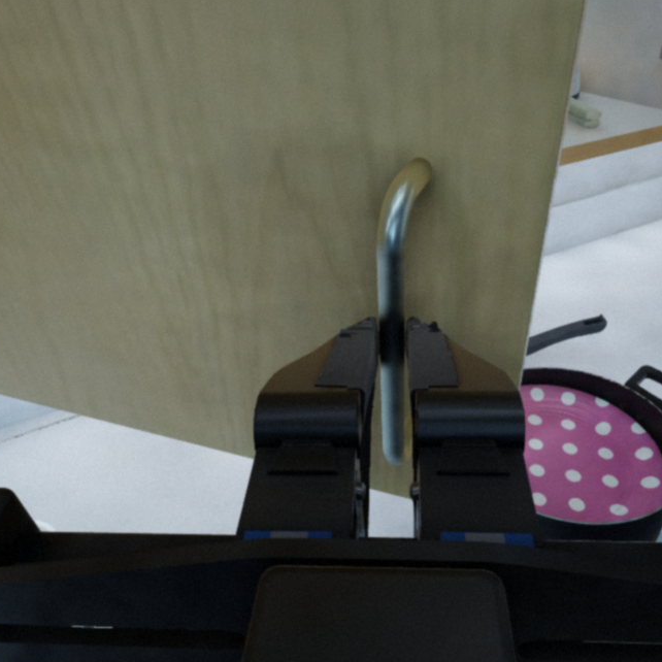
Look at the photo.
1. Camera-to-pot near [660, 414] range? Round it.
24 inches.
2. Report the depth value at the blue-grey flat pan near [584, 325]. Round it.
32 inches.
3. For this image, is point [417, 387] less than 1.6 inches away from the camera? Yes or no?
No.
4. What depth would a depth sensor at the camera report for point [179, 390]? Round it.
11 inches.
